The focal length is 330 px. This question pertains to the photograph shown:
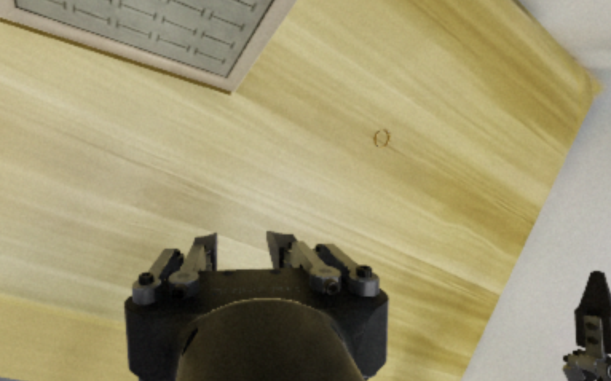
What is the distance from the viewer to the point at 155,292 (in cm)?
10.5

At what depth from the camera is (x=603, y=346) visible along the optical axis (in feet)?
1.02

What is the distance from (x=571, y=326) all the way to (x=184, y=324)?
1.895ft

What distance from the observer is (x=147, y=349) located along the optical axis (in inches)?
3.88

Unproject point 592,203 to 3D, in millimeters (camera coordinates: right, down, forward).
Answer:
(364, 14, 574)

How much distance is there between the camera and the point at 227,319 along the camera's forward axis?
0.271 feet

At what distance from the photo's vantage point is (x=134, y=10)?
20.9 centimetres

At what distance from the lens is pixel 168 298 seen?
4.32 inches

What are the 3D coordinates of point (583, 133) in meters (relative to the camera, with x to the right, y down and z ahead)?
(0.389, -0.091, 0.627)

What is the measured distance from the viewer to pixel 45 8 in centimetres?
19.5

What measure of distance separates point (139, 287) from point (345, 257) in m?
0.08

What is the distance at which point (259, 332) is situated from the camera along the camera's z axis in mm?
76

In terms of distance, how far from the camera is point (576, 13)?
0.48 metres

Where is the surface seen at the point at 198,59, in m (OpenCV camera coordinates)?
(-0.097, -0.110, 0.260)

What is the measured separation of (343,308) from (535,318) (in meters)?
0.55
